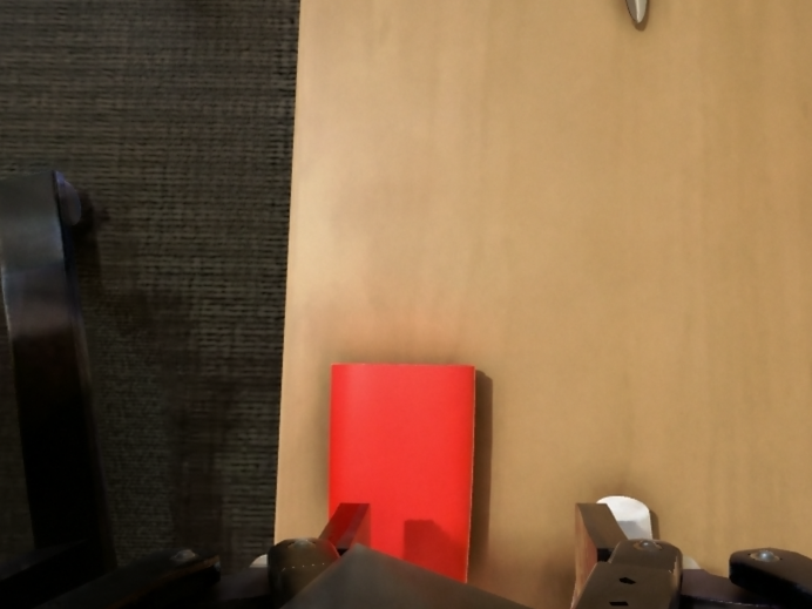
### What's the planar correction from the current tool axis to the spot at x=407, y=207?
2.1 centimetres to the left, 8.9 centimetres up

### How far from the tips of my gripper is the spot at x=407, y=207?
10.8 centimetres

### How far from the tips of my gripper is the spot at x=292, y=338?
9.2 centimetres

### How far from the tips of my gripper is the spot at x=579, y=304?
8.7 centimetres

